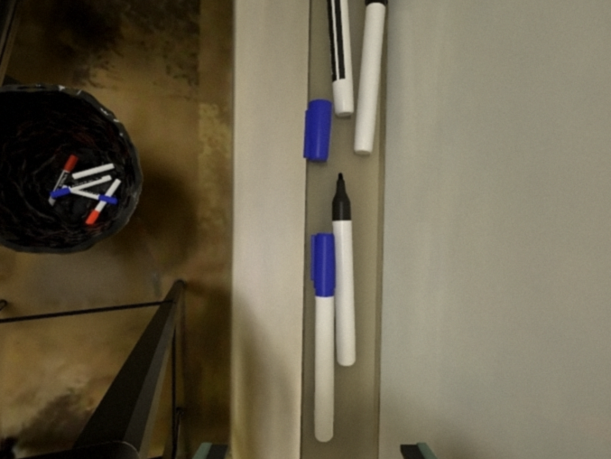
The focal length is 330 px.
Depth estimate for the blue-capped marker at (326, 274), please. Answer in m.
The camera is 0.213 m from the blue-capped marker at (326, 274).
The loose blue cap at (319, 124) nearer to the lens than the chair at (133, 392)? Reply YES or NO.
YES
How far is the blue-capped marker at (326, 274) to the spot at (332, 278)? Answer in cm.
0.6 cm
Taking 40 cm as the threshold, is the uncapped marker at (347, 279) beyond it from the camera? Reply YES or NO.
NO
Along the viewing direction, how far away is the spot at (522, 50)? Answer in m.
Somewhere near 0.145 m.
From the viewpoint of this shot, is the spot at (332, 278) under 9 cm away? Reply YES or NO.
NO
